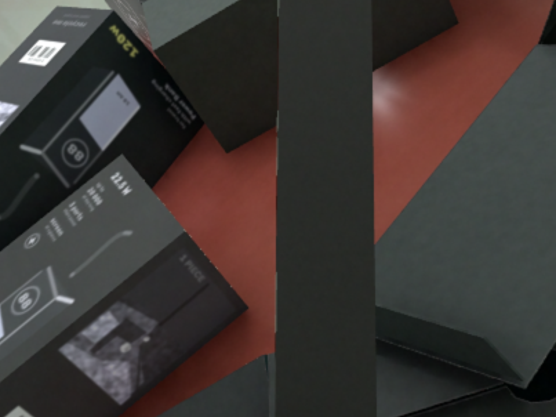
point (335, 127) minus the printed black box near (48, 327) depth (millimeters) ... -350
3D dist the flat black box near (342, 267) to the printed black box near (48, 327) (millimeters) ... 379
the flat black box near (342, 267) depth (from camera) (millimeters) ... 111
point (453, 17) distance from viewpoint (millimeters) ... 588
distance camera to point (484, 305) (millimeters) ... 319
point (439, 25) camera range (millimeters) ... 590
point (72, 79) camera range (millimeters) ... 590
